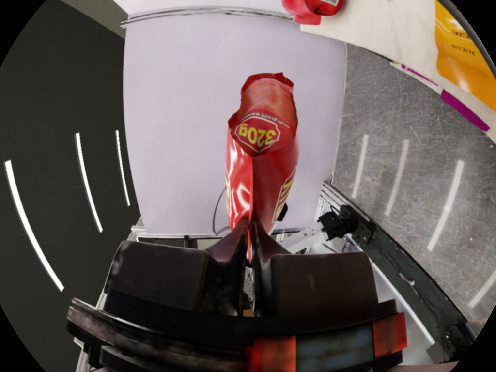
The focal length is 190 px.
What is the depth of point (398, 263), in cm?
41.2
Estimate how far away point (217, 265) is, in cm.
4.3
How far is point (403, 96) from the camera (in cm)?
37.6
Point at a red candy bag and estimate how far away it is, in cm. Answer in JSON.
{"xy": [260, 121], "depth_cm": 11.5}
